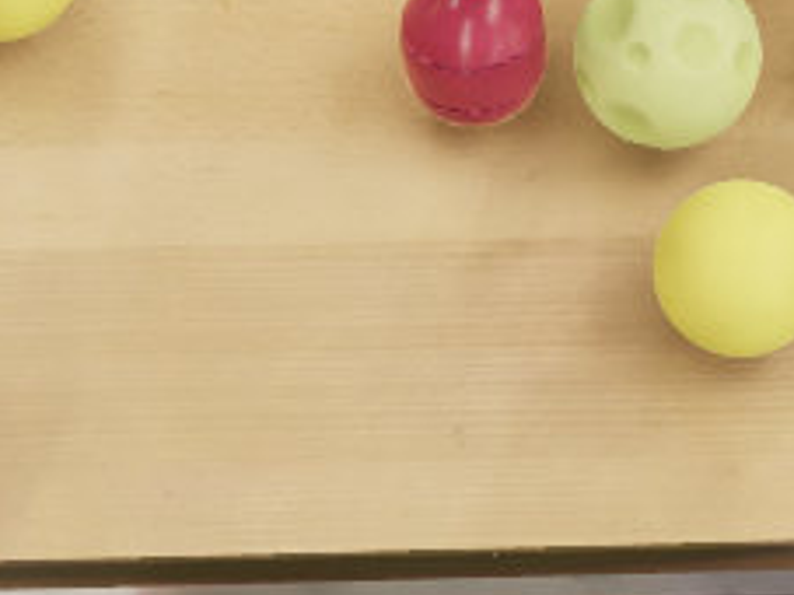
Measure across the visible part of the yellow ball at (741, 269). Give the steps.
True span: about 5.9 cm
Opposite edges: (741, 182), (741, 356)
Span in the image = 356 - 182 = 174 px
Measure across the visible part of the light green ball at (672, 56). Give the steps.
True span: about 6.5 cm
Opposite edges: (574, 56), (762, 56)
Span in the image = 762 - 574 = 188 px
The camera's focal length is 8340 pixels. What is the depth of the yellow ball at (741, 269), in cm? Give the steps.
Depth = focal length * true span / span in the image = 8340 * 5.9 / 174 = 282.8 cm
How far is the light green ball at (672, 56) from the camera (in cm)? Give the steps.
Depth = focal length * true span / span in the image = 8340 * 6.5 / 188 = 288.4 cm
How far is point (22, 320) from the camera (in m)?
2.86
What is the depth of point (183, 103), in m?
2.91
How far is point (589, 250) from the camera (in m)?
2.88
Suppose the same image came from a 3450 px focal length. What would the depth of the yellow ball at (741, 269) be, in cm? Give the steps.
Depth = focal length * true span / span in the image = 3450 * 5.9 / 174 = 117.0 cm
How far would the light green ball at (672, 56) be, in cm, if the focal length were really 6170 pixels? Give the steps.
Depth = focal length * true span / span in the image = 6170 * 6.5 / 188 = 213.3 cm
